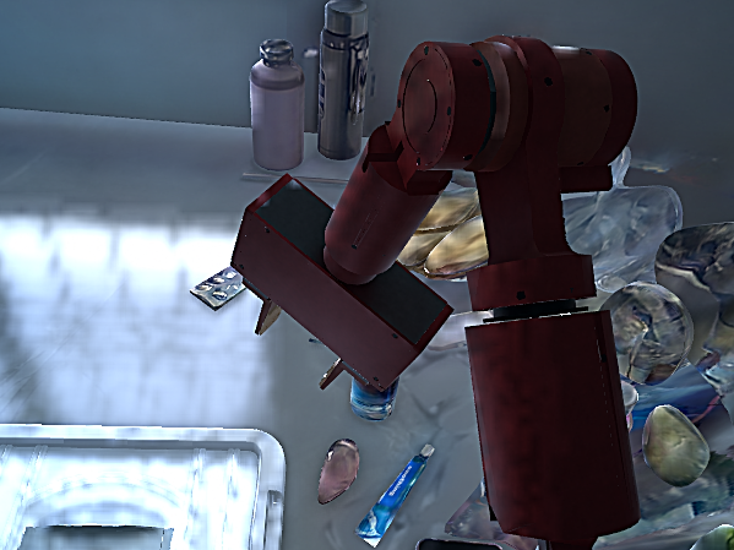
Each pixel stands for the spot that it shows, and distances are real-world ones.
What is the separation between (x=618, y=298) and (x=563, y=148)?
1.549 feet

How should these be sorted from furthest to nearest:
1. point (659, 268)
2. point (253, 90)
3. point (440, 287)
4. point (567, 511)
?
1. point (253, 90)
2. point (440, 287)
3. point (659, 268)
4. point (567, 511)

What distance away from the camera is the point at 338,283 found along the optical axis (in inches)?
16.63

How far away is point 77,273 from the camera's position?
84.0 centimetres

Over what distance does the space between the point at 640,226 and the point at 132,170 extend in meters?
0.700

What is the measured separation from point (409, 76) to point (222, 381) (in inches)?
19.44

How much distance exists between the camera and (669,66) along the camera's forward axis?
1.029m

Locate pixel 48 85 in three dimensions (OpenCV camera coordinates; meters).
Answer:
(-0.502, -0.299, 1.077)

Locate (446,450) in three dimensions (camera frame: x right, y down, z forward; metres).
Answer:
(0.081, 0.178, 0.695)

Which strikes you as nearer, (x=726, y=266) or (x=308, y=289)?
(x=308, y=289)

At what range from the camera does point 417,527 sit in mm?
632

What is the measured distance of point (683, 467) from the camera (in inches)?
24.95

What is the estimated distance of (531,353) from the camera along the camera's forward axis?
0.950ft

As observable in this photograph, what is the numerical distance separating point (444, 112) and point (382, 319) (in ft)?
0.518

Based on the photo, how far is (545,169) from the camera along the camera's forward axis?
12.18 inches

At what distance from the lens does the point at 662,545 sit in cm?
63.5

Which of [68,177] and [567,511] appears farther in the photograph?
[68,177]

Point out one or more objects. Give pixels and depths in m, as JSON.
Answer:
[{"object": "clear lid", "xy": [642, 320], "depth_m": 0.723}, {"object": "silver blister pack", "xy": [216, 294], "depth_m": 0.825}, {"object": "pink thermos bottle", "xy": [270, 150], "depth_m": 1.002}, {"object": "steel thermos bottle", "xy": [338, 105], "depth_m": 0.998}, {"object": "pear", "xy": [684, 456], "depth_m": 0.632}, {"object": "blue tube", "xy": [417, 466], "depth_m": 0.662}]
